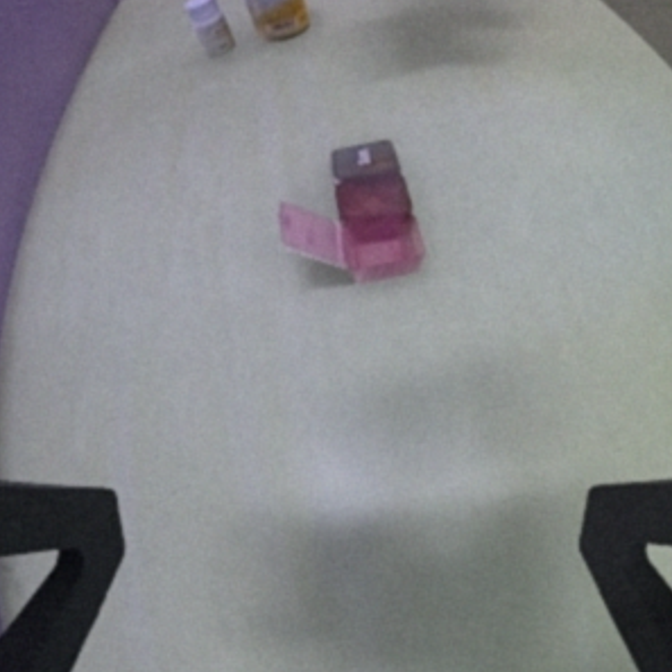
Operator: gripper axis vs the surface at (358,161): inside 5cm? Answer in JSON.
Robot: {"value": false}
Operator: How far past the fingertips, in the pointing direction, is the pill bottle at (272,14), in cm? Answer in JSON.
Robot: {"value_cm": 24.6}
Operator: which direction should the robot hand go, and how much, to face the pill bottle at (272,14) straight on
(in cm) Answer in JSON. Count left and up as positive.
Robot: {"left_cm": 6.5, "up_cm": 29.9}
Operator: In the direction the gripper is pointing, how far off is the surface at (358,161), in cm? Answer in JSON.
Robot: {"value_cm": 17.3}
Operator: Side of the surface at (399,207) with respect to the end effector: left or right? Answer in JSON.
Robot: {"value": "right"}
Operator: How much does the wrist need to advance for the fingertips to be even with the surface at (399,207), in cm? Answer in JSON.
Robot: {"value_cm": 15.6}
